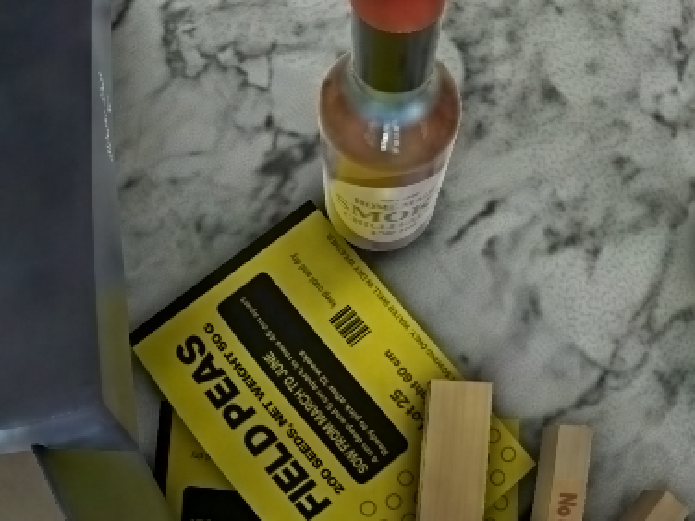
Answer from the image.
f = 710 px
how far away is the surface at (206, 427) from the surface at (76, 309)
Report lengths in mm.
~123mm
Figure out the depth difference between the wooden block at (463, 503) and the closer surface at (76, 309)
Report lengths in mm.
~85mm
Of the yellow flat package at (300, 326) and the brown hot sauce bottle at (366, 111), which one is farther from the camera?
the yellow flat package
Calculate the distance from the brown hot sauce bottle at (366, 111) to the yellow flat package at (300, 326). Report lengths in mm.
~118mm
